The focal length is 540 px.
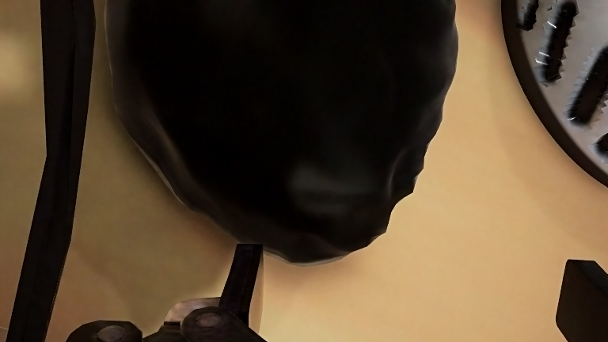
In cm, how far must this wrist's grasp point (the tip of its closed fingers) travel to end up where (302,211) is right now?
4.3

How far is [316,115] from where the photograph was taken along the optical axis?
7.04 inches

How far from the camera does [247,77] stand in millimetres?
182

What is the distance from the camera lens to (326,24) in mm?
185

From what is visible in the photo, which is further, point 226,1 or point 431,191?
point 431,191

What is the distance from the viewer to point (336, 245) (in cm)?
20.9

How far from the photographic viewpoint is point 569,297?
0.494ft

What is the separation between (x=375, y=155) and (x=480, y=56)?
0.18 m

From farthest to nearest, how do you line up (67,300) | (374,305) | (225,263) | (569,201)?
(569,201) > (374,305) > (225,263) > (67,300)

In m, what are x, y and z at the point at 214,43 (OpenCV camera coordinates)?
(-0.030, -0.043, 0.182)

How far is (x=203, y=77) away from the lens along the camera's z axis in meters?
0.18

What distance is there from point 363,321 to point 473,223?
3.47 inches

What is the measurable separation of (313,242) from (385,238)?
3.15 inches

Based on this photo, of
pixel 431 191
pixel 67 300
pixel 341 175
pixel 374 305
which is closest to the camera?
pixel 341 175

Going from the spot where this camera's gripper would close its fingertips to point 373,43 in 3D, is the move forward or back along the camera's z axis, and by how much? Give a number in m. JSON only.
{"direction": "forward", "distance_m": 0.021}

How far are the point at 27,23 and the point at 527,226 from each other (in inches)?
11.08

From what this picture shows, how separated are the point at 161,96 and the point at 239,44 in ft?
0.11

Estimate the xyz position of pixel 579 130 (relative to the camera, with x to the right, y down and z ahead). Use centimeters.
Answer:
(16.6, -2.5, 32.8)

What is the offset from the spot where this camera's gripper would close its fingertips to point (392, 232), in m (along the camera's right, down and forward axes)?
(0.015, 0.003, 0.113)

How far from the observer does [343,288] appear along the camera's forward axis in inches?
10.40

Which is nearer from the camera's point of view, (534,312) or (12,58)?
(12,58)

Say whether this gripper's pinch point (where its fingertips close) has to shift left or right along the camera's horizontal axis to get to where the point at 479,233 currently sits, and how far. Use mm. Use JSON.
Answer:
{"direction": "right", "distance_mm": 68}

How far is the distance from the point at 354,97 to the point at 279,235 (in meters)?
0.06

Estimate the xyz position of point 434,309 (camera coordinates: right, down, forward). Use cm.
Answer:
(6.8, 7.2, 28.3)

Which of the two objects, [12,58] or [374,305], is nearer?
[12,58]

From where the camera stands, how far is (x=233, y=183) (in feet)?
0.64

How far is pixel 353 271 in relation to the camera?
268mm
